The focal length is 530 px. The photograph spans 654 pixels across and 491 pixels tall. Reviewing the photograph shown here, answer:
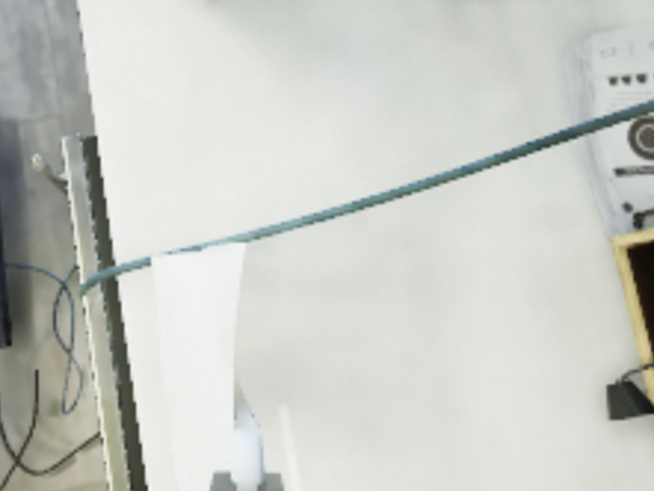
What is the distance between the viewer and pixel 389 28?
534 mm

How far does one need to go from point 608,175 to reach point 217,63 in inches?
15.33

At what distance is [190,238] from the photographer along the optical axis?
0.47 m

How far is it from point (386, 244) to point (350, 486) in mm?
220

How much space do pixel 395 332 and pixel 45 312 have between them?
104.4 centimetres

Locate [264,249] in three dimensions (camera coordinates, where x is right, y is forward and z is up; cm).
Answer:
(-6.2, 48.0, -0.5)

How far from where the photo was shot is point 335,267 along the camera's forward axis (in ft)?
1.61

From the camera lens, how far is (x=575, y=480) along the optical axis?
0.52 meters

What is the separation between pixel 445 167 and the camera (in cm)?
52.8

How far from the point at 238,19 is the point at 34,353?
1.05 meters

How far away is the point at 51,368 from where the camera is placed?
47.13 inches

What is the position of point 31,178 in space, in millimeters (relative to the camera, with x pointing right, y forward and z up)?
(-756, 1240, 167)

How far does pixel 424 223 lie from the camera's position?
1.693 feet

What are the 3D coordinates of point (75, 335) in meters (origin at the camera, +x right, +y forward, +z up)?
(-0.629, 1.218, -0.225)

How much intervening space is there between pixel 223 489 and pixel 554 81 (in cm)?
54.3

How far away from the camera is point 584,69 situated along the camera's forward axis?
1.858 ft

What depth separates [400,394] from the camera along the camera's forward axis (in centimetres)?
49.0
